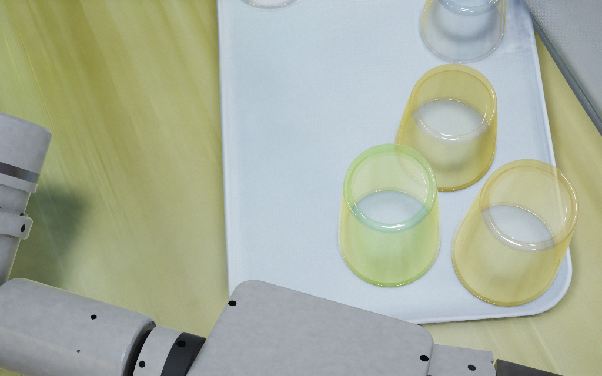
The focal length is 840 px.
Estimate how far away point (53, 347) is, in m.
0.465
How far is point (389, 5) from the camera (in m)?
0.730
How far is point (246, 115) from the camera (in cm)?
71.2
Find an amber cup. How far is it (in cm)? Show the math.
Position in the image: (462, 151)
Edge pixels: (403, 112), (496, 143)
Span in pixels = sqrt((496 - 403)**2 + (143 - 112)**2) = 98 px
Physical span ~ 7.7 cm
Distance from the camera = focal length * physical span / span in pixels = 840 * 7.7 / 98 = 66.0 cm
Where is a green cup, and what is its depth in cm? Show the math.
Position in the image: (383, 194)
Edge pixels: (339, 215), (440, 215)
Span in pixels = 440 - 339 = 101 px
Physical span ~ 6.8 cm
Distance from the camera = focal length * physical span / span in pixels = 840 * 6.8 / 101 = 56.6 cm
